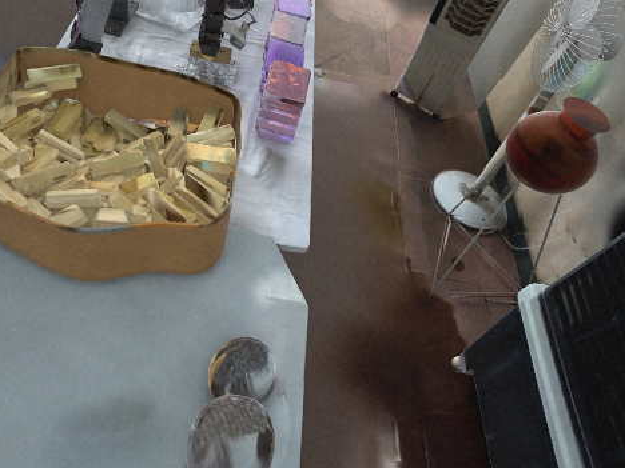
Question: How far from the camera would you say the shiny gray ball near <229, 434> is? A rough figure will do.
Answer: About 75 cm

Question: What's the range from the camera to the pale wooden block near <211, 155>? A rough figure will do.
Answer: About 102 cm

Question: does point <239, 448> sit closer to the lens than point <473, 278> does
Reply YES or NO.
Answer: YES

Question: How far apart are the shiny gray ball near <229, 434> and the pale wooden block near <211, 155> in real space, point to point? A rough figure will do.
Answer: About 57 cm

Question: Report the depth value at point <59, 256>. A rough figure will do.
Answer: About 91 cm

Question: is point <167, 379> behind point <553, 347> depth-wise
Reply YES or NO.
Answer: NO

